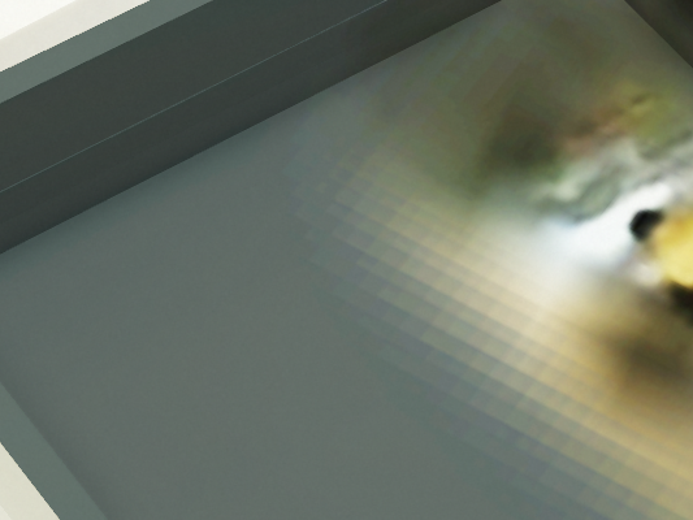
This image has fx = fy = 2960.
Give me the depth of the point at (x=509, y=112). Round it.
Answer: Looks like 54 cm.
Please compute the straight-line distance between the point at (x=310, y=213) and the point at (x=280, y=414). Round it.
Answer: Best guess: 4 cm.
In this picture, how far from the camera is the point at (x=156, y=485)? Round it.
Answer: Looks like 49 cm.
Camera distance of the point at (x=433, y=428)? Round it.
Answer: The camera is 50 cm from the point at (x=433, y=428).
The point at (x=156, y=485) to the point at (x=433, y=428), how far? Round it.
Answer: That's roughly 5 cm.
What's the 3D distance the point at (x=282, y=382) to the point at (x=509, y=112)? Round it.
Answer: It's about 7 cm.
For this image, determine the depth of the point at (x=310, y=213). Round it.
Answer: About 53 cm.
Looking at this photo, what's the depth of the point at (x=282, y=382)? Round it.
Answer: 51 cm.
